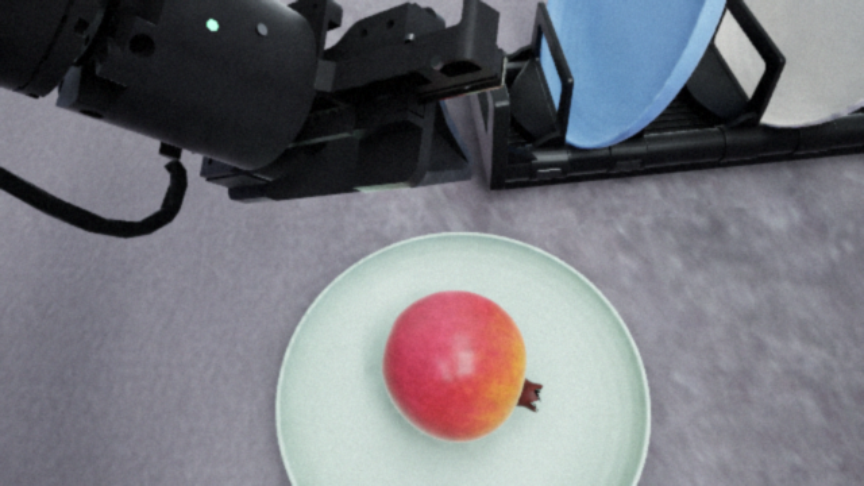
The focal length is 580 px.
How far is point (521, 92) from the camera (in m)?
0.451
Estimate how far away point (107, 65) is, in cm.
14.4
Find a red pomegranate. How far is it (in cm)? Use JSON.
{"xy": [443, 388], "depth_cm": 26.7}
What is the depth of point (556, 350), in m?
0.351
